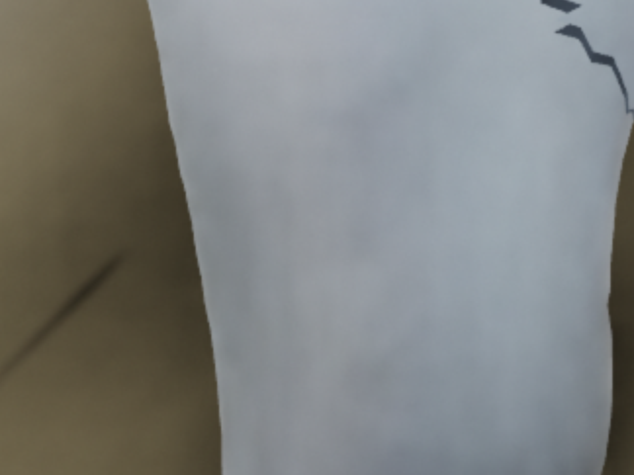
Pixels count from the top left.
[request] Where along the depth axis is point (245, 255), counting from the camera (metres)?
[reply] 0.131m or so.
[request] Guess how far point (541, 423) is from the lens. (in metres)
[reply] It's about 0.128m away.
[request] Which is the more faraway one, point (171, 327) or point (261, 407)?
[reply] Point (171, 327) lies farther out.
